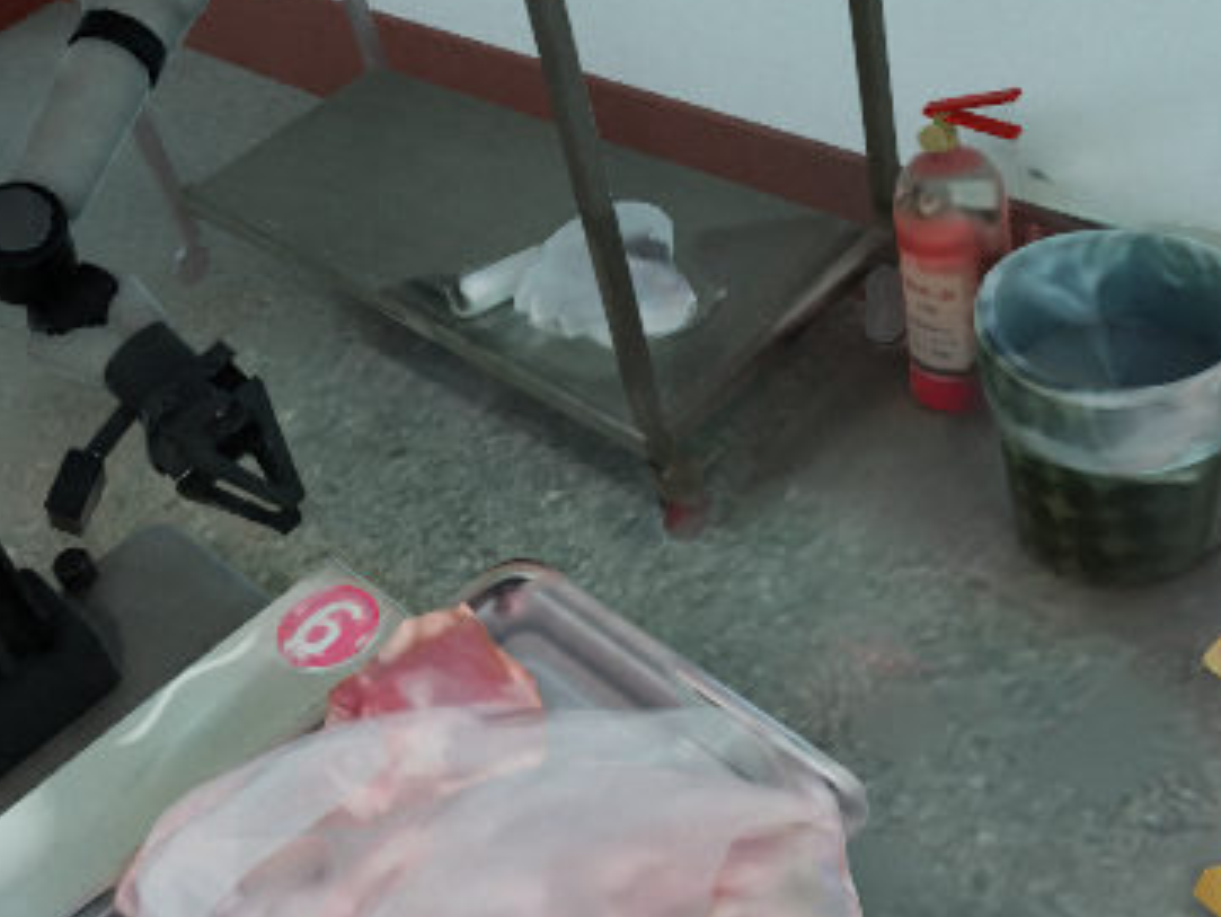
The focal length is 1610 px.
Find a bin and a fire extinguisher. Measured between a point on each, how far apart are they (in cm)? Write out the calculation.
Bin: at (1151, 346), depth ≈ 147.6 cm
Fire extinguisher: at (938, 191), depth ≈ 155.5 cm
Gap across the image ≈ 23.0 cm
Depth gap = 155.5 − 147.6 = 7.9 cm
Straight-line distance = √(gap across the image² + depth gap²) = √(23.0² + 7.9²) = 24.3 cm
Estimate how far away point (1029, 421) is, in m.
1.389
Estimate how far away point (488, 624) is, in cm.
104.3
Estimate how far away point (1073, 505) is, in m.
1.437
